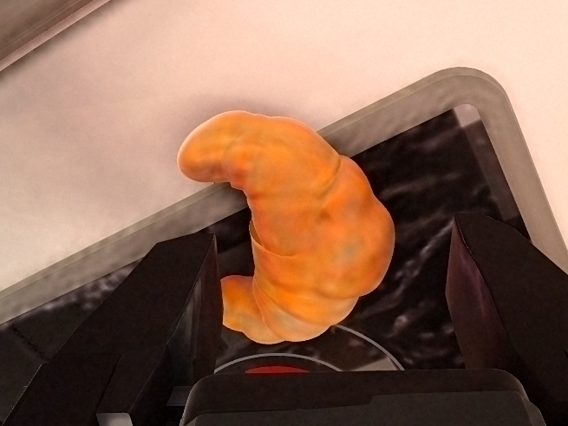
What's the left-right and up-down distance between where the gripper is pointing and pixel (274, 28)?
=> Aiming the tool tip at pixel (274, 28) without moving forward requires 1.3 centimeters to the left and 4.7 centimeters up.
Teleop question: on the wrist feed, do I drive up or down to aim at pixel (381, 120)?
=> Per the wrist feed, pointing the jaws at pixel (381, 120) needs a move up.
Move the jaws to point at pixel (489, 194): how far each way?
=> The alignment correction needed for pixel (489, 194) in the gripper's frame is 4.0 centimeters to the right and 0.7 centimeters up.
